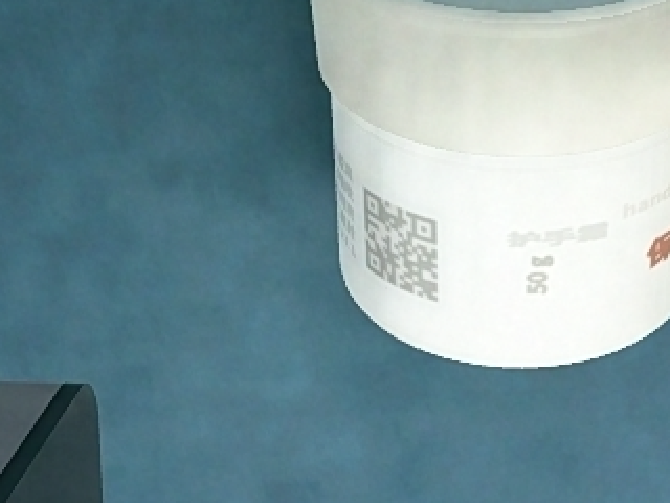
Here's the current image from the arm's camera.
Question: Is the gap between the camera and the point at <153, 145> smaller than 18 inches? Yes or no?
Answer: yes

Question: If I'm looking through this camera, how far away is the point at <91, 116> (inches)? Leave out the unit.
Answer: 11.3

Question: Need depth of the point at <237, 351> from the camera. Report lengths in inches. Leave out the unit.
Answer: 12.1

